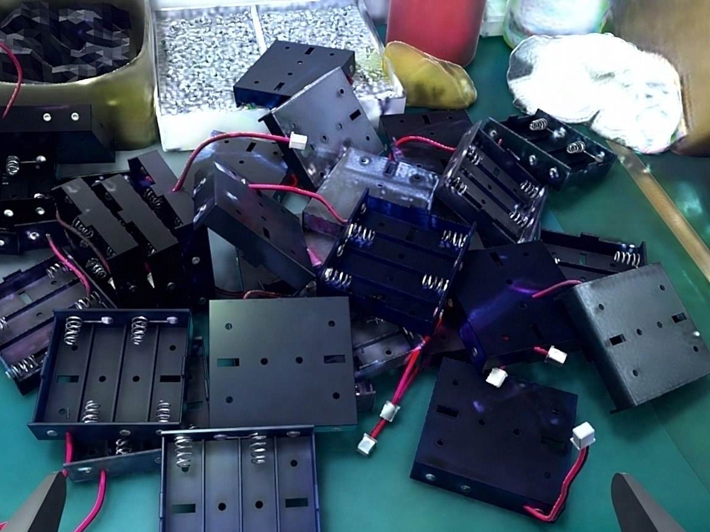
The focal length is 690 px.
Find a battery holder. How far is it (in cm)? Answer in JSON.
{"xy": [664, 361], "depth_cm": 31.2}
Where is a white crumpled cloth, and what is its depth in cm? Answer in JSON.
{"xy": [626, 100], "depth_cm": 44.7}
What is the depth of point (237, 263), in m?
0.37
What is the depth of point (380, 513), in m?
0.29
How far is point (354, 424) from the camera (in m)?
0.29
